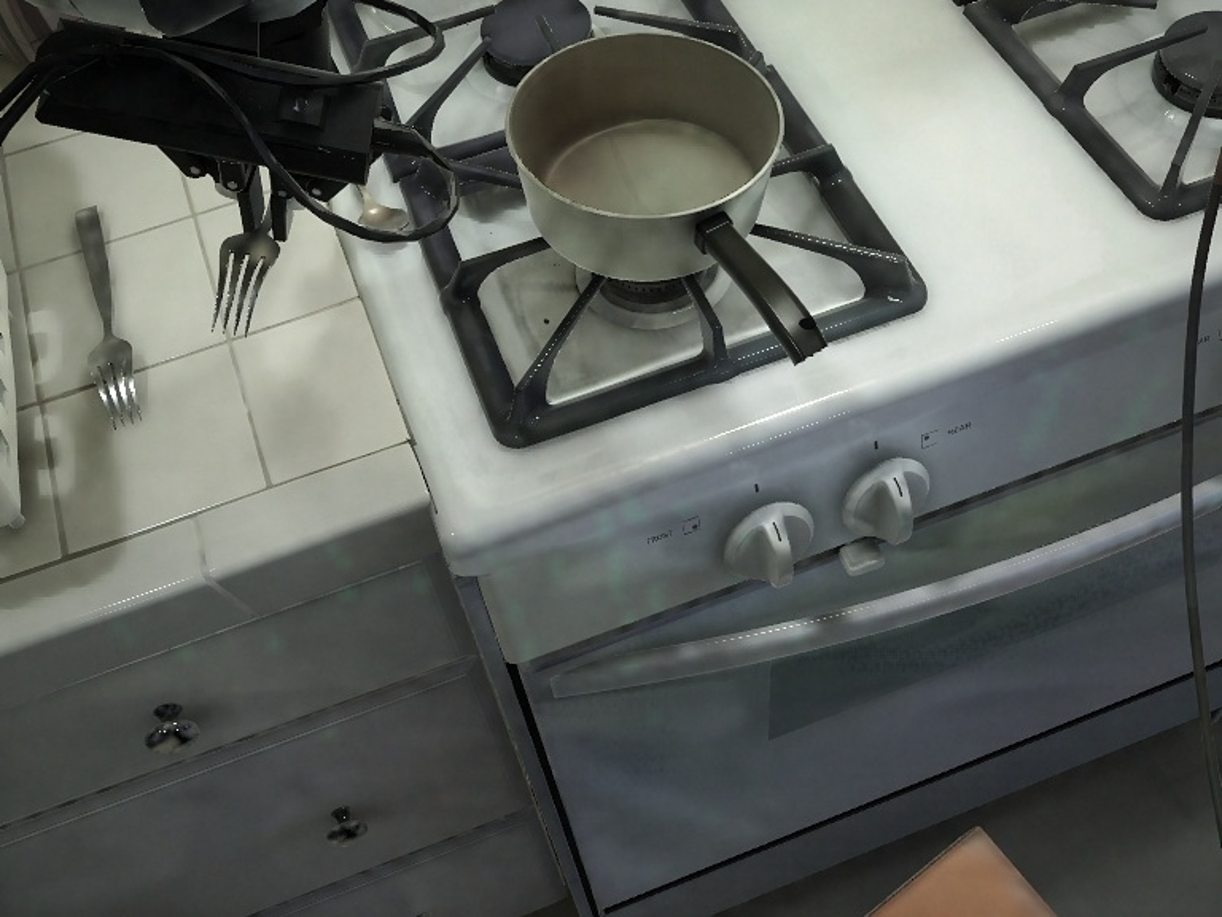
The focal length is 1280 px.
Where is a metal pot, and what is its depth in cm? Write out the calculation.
Pixel: (681, 190)
Opposite edges: (539, 231), (766, 187)
Size in the image = √((766 - 539)² + (231 - 187)²) = 231 px
Physical size ≈ 12.9 cm
Depth = focal length × physical size / size in the image = 1280 × 12.9 / 231 = 71.5 cm
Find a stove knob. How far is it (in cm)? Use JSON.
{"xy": [767, 527], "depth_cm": 70.7}
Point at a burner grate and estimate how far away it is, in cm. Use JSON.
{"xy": [514, 408], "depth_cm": 69.3}
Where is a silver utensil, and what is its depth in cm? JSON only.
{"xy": [89, 225], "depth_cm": 80.2}
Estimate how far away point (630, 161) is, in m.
0.780
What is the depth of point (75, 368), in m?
0.751
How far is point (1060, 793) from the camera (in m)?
1.489
